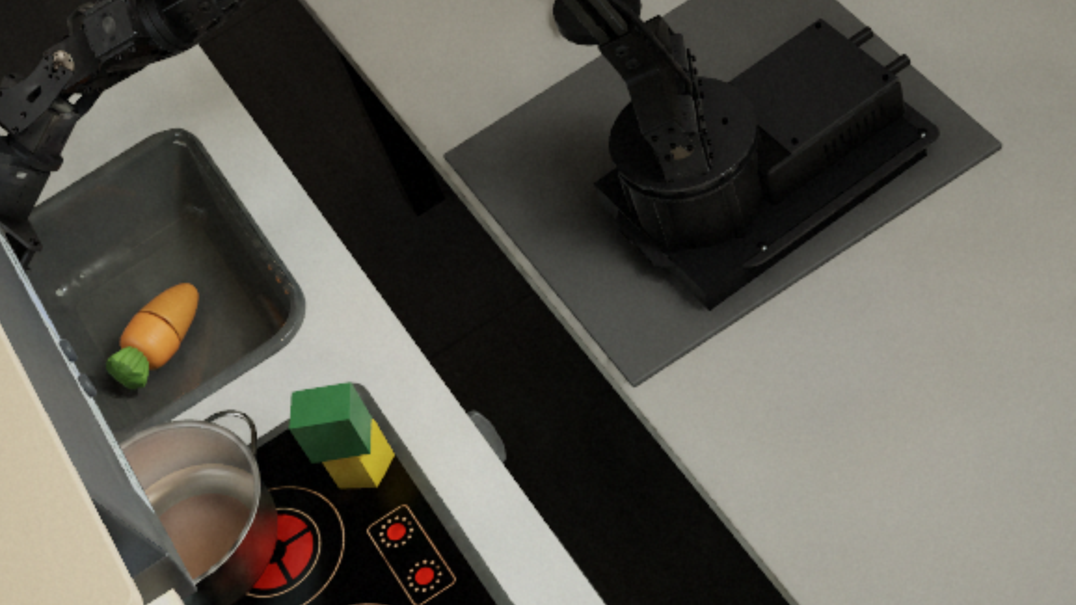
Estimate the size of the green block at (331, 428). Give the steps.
True span ≈ 4.6 cm
Endpoints: (324, 385), (336, 459)
Apparent span = sqrt((336 - 324)^2 + (459 - 385)^2) = 75 px
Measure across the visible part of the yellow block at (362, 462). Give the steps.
True span ≈ 4.0 cm
Endpoints: (337, 485), (386, 443)
Apparent span = sqrt((386 - 337)^2 + (485 - 443)^2) = 65 px
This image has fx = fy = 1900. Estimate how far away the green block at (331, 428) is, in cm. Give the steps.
Distance = focal length * true span / apparent span = 1900 * 4.6 / 75 = 116.5 cm
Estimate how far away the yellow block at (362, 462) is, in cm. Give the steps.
Distance = focal length * true span / apparent span = 1900 * 4.0 / 65 = 116.9 cm
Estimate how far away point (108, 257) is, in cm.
140.5
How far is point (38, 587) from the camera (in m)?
0.674
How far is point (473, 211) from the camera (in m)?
1.444
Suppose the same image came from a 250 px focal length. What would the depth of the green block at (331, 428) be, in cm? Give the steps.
Distance = focal length * true span / apparent span = 250 * 4.6 / 75 = 15.3 cm
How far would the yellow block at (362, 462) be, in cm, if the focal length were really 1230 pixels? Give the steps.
Distance = focal length * true span / apparent span = 1230 * 4.0 / 65 = 75.7 cm
